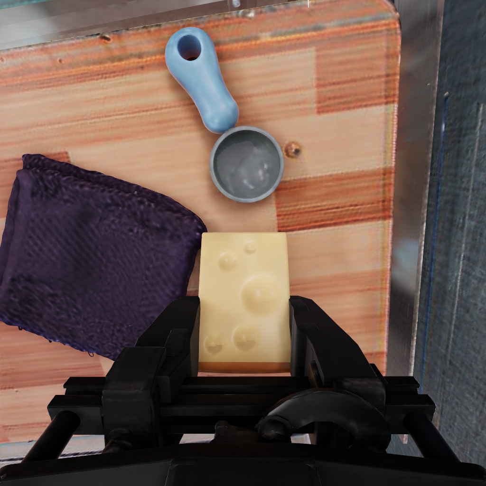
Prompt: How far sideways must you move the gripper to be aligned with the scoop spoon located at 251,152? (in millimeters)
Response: right: 4 mm

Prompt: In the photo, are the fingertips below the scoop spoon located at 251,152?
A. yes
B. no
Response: A

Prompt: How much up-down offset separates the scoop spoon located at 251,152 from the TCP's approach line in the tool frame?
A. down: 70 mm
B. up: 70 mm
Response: B

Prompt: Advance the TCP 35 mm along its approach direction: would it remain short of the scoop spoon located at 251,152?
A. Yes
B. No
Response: A

